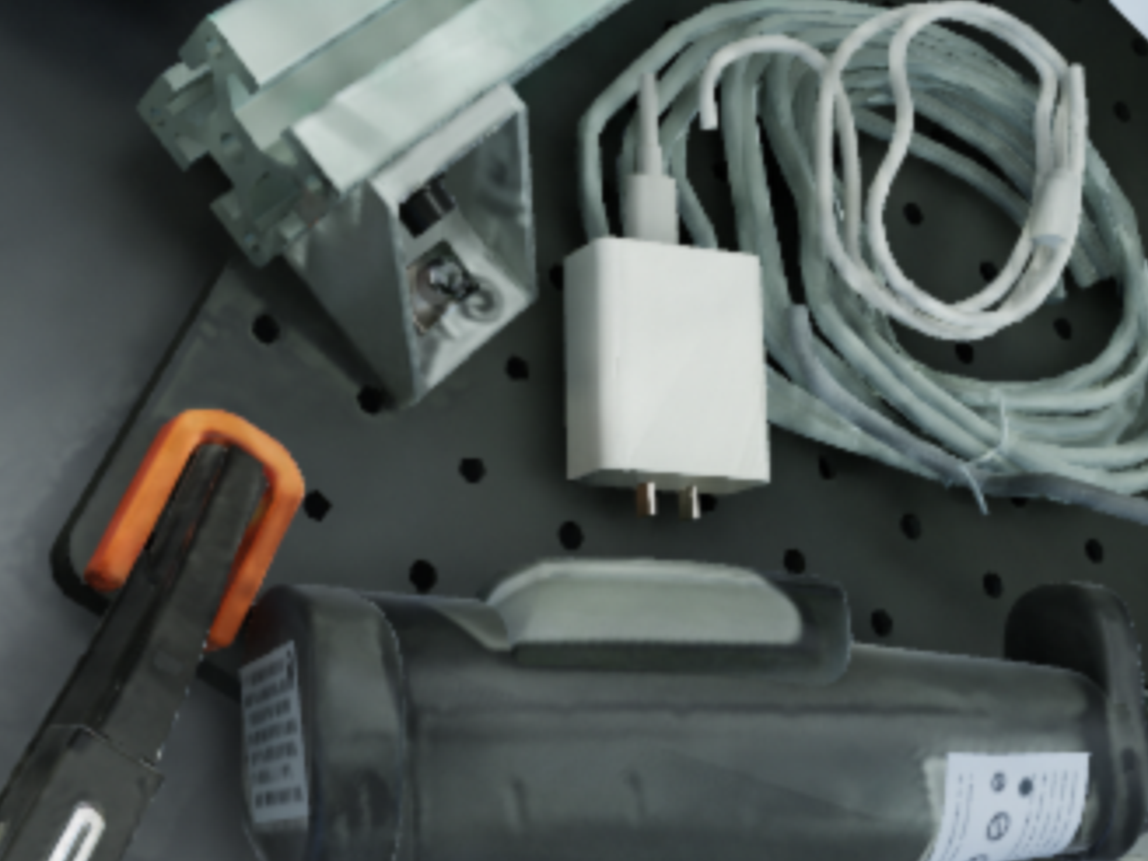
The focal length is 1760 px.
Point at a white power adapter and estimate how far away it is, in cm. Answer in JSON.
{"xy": [628, 407], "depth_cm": 34.8}
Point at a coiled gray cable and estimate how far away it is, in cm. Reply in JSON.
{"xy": [1069, 180], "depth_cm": 40.9}
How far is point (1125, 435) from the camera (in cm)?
43.2
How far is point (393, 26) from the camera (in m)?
0.34
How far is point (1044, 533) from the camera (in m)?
0.42
